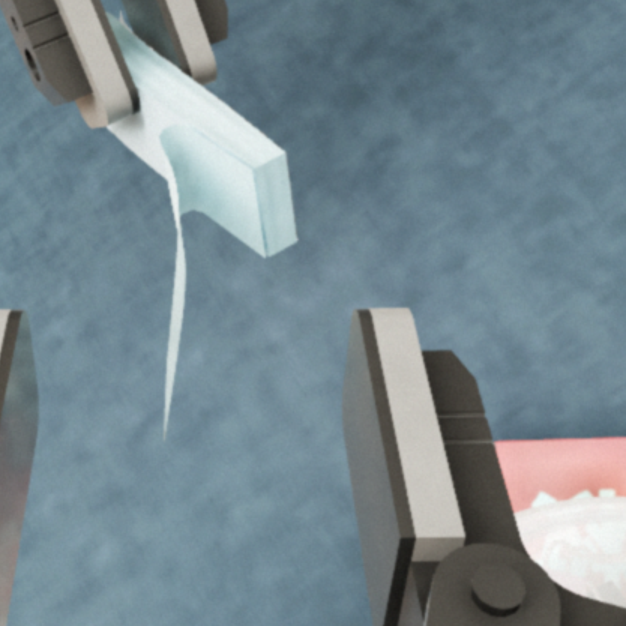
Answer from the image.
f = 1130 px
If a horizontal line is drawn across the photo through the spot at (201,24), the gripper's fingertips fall below it.
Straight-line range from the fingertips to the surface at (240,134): 2.2in.
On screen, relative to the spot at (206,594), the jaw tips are higher.
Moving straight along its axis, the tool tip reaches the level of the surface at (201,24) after 3.2in.
